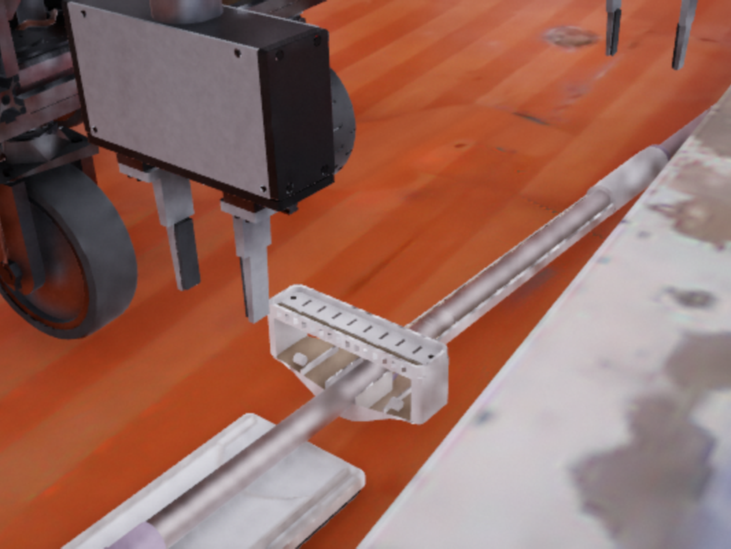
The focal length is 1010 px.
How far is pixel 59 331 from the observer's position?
33.01 inches

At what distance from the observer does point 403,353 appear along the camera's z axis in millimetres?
706

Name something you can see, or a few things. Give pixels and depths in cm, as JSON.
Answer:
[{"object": "long metal rod", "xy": [214, 492], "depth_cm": 64.8}]

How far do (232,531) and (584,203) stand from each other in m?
0.516

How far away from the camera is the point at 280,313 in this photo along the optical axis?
2.464 feet

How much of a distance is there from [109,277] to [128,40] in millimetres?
301

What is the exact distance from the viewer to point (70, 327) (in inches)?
32.63

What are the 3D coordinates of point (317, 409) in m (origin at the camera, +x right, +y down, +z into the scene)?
(-0.034, 0.096, 0.717)

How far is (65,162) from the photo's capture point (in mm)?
777

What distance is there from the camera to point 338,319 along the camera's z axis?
0.746m

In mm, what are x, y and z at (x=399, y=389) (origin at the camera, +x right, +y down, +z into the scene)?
(26, 88, 768)

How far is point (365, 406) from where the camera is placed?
74.9 cm

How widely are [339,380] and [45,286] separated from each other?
0.862 feet

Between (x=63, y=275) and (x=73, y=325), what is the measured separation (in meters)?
0.047

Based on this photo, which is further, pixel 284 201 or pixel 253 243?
pixel 253 243

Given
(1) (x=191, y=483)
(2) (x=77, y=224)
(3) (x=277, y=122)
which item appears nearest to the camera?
(3) (x=277, y=122)

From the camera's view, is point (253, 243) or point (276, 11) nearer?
point (253, 243)

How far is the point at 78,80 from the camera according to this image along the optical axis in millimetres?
565
